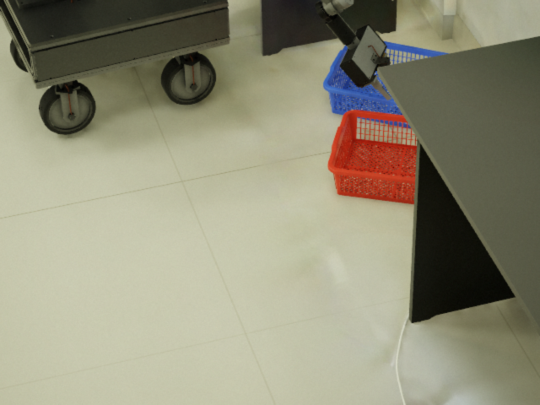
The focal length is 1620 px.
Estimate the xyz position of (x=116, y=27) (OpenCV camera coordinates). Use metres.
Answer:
(-0.395, -0.452, 4.173)

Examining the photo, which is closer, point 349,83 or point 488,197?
point 488,197

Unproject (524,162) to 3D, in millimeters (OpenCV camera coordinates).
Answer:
(492, -78, 3127)

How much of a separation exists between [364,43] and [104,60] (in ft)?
2.252

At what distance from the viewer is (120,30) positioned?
4.183m

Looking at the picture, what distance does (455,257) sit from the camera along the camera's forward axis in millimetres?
3732

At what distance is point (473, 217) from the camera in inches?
118.27

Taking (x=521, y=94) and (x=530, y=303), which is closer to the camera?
(x=530, y=303)

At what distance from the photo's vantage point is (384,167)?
4.278 metres

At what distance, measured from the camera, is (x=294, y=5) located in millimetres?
4621

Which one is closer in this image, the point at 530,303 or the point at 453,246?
the point at 530,303

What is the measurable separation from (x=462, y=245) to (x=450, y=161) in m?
0.615

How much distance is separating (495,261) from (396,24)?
1955mm

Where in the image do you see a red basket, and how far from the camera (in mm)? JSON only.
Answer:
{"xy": [346, 127], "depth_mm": 4305}

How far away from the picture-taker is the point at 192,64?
4.388m

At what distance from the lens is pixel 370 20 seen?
473.4cm

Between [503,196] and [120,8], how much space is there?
152.8 cm

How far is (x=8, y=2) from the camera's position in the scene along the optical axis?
4286 mm
